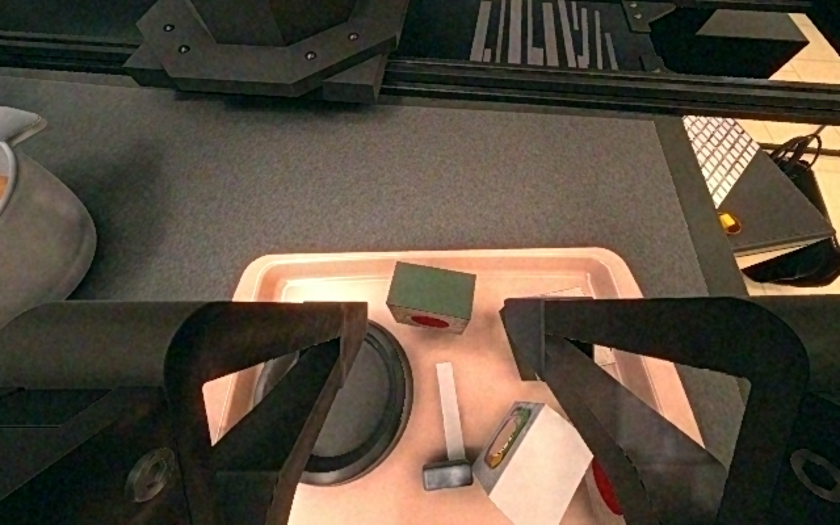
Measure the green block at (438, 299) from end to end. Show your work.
True size: about 3.6 cm
Edge pixels: (388, 290), (472, 305)
Size in pixels = sqrt((472 - 388)^2 + (305 - 290)^2) = 85 px
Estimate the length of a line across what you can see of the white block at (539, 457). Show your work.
True size: about 3.6 cm
Edge pixels: (503, 513), (564, 420)
Size in pixels = sqrt((564 - 503)^2 + (513 - 420)^2) = 111 px
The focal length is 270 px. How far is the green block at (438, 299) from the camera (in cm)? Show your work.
Distance from the camera = focal length * true size / size in pixels = 270 * 3.6 / 85 = 11.4 cm
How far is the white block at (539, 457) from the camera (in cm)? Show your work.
Distance from the camera = focal length * true size / size in pixels = 270 * 3.6 / 111 = 8.8 cm
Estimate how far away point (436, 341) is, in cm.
14.4
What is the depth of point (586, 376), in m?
0.071
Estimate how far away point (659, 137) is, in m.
0.208
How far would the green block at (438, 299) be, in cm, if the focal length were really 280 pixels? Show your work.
Distance from the camera = focal length * true size / size in pixels = 280 * 3.6 / 85 = 11.9 cm
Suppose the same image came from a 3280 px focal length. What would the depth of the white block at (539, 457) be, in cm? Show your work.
Distance from the camera = focal length * true size / size in pixels = 3280 * 3.6 / 111 = 106.4 cm
